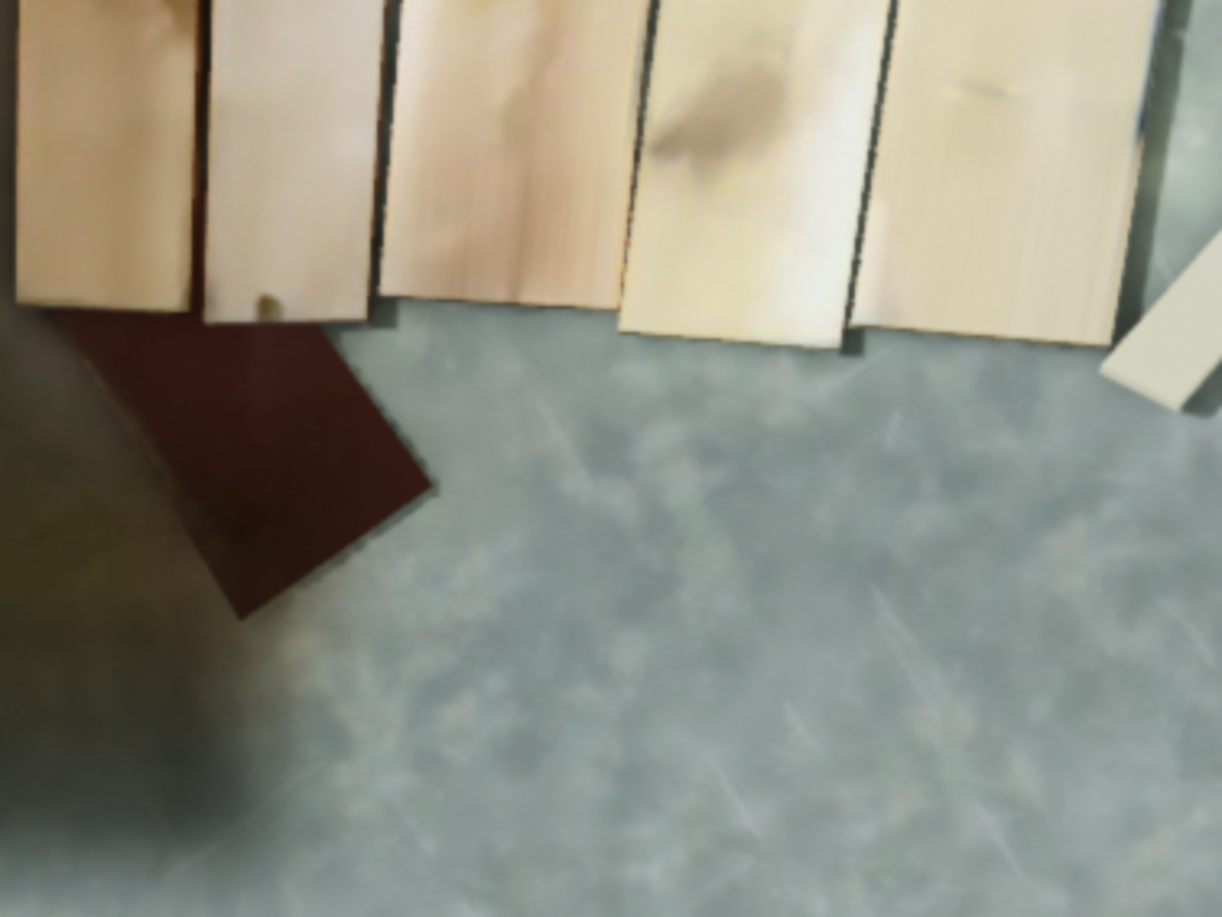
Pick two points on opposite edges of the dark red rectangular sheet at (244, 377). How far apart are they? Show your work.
True size ≈ 6.5 cm
Opposite edges: (140, 452), (318, 325)
Size in pixels = √((318 - 140)² + (452 - 325)²) = 219 px
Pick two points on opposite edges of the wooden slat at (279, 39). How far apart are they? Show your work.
True size ≈ 5.1 cm
Opposite edges: (211, 38), (386, 42)
Size in pixels = √((386 - 211)² + (42 - 38)²) = 175 px
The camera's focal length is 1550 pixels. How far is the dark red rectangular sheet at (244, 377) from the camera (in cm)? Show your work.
Depth = focal length × true size / size in pixels = 1550 × 6.5 / 219 = 46.0 cm
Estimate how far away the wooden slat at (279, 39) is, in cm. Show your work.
Depth = focal length × true size / size in pixels = 1550 × 5.1 / 175 = 45.2 cm
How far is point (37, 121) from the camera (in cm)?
45.0
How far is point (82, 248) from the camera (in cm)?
45.1
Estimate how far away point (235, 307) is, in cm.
44.7
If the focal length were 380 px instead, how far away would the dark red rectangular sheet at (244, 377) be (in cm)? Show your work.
Depth = focal length × true size / size in pixels = 380 × 6.5 / 219 = 11.3 cm
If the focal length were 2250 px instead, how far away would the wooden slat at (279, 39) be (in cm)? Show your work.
Depth = focal length × true size / size in pixels = 2250 × 5.1 / 175 = 65.6 cm
